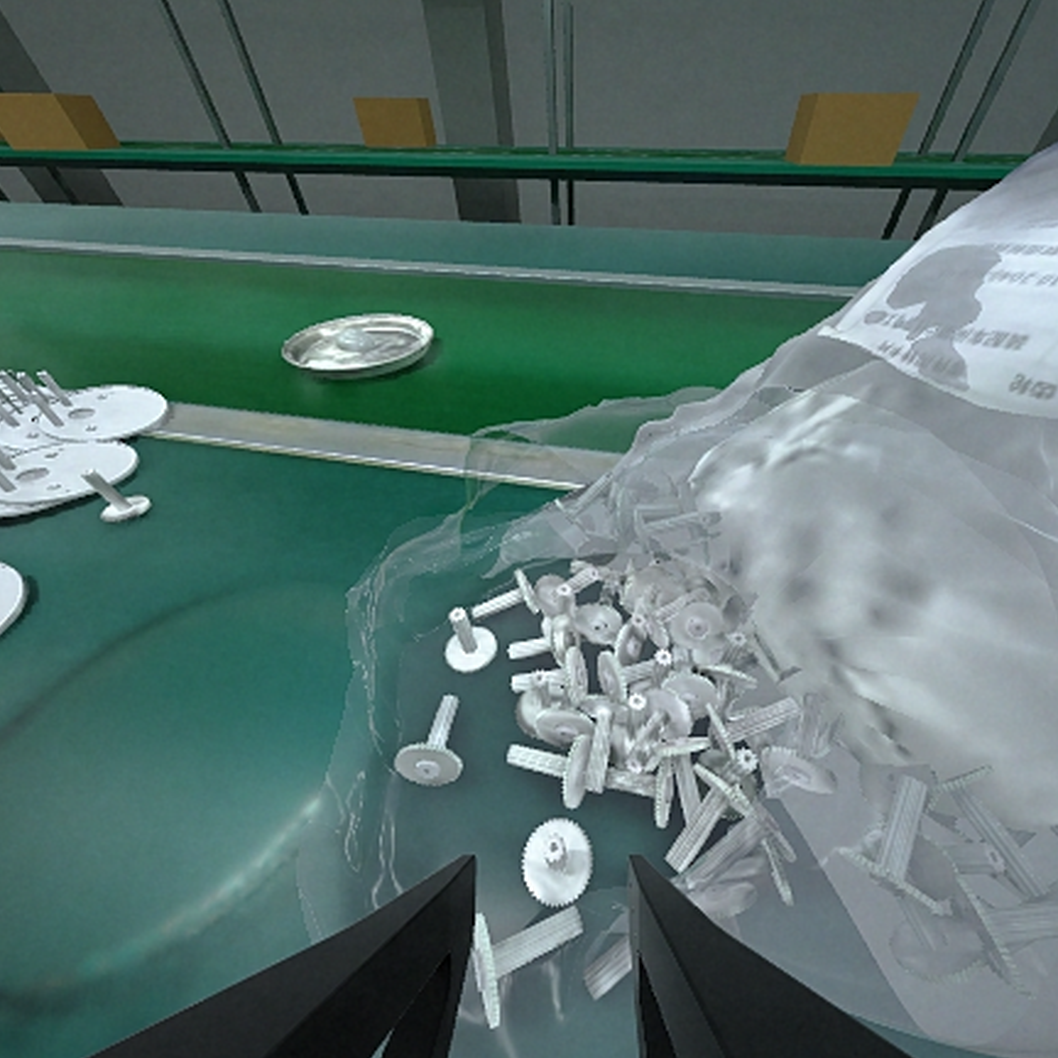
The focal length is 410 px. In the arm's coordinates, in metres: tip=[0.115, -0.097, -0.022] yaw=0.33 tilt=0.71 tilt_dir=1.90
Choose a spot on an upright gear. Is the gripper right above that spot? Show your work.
Upright gear: at (554, 880)
Spot straight below the gripper: (561, 903)
Offset right in the picture: about -0.002 m
Offset up in the picture: about 0.005 m
Picture right, in the arm's axes = (cos(yaw), sin(yaw)) = (cos(0.33), sin(0.33)) = (0.946, 0.324)
Picture up, in the arm's axes = (-sin(yaw), cos(yaw)) = (-0.324, 0.946)
Move = offset right * picture right + offset up * picture up = -0.002 * (0.946, 0.324) + 0.005 * (-0.324, 0.946) = (-0.004, 0.004) m
Goal = tip + move = (0.115, -0.097) + (-0.004, 0.004) = (0.111, -0.093) m
Length of the move = sqrt((-0.004)^2 + 0.004^2) = 0.006 m
Lined up (within 0.02 m)? 0.006 < 0.02, so yes
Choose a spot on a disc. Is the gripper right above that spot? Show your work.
Disc: at (18, 432)
Spot straight below the gripper: (561, 903)
Offset right in the picture: about -0.361 m
Offset up in the picture: about 0.229 m
Picture right, in the arm's axes = (cos(yaw), sin(yaw)) = (cos(0.33), sin(0.33)) = (0.946, 0.324)
Picture up, in the arm's axes = (-sin(yaw), cos(yaw)) = (-0.324, 0.946)
Move = offset right * picture right + offset up * picture up = -0.361 * (0.946, 0.324) + 0.229 * (-0.324, 0.946) = (-0.416, 0.100) m
Goal = tip + move = (0.115, -0.097) + (-0.416, 0.100) = (-0.301, 0.003) m
Length of the move = sqrt((-0.416)^2 + 0.100^2) = 0.428 m
Lined up (within 0.02 m)? 0.428 >= 0.02, so no
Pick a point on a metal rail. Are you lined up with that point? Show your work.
Metal rail: at (248, 427)
Spot straight below the gripper: (561, 903)
Offset right in the picture: about -0.231 m
Offset up in the picture: about 0.254 m
Picture right, in the arm's axes = (cos(yaw), sin(yaw)) = (cos(0.33), sin(0.33)) = (0.946, 0.324)
Picture up, in the arm's axes = (-sin(yaw), cos(yaw)) = (-0.324, 0.946)
Move = offset right * picture right + offset up * picture up = -0.231 * (0.946, 0.324) + 0.254 * (-0.324, 0.946) = (-0.301, 0.165) m
Goal = tip + move = (0.115, -0.097) + (-0.301, 0.165) = (-0.186, 0.068) m
Length of the move = sqrt((-0.301)^2 + 0.165^2) = 0.343 m
Lined up (within 0.02 m)? 0.343 >= 0.02, so no
